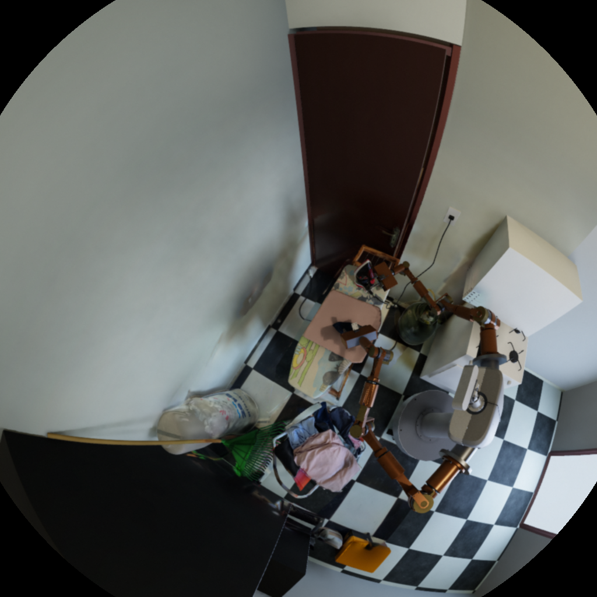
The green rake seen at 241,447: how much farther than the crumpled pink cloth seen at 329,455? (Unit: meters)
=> ~0.21 metres
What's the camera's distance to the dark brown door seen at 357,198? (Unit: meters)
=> ~1.41 metres
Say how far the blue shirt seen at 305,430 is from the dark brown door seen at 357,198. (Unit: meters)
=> ~1.50 metres
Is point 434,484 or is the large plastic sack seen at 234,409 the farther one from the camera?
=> the large plastic sack seen at 234,409
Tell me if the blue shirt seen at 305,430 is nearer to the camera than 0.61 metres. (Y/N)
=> N
